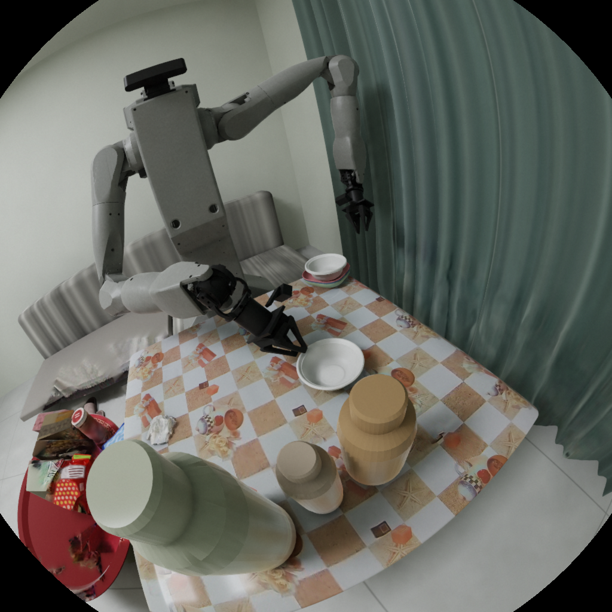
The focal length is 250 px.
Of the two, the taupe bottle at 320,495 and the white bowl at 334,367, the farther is the white bowl.
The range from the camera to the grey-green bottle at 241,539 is 0.143 m.
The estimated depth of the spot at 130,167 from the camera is 0.562 m.
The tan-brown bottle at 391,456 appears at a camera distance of 0.217 m.
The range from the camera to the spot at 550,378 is 0.532 m.
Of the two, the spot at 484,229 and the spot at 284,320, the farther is the spot at 484,229.
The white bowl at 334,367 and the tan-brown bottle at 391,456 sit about 0.320 m from each other.
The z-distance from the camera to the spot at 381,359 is 0.530 m.
